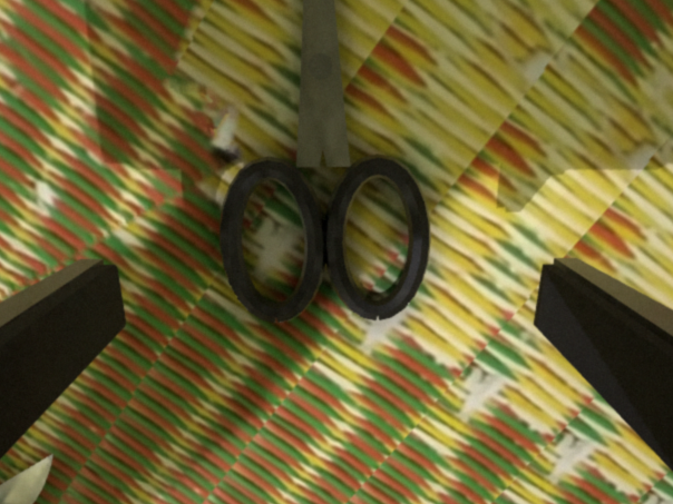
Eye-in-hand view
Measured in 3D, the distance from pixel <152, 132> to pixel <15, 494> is 121 mm.
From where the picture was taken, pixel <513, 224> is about 124 mm away.
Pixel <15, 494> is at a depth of 138 mm.
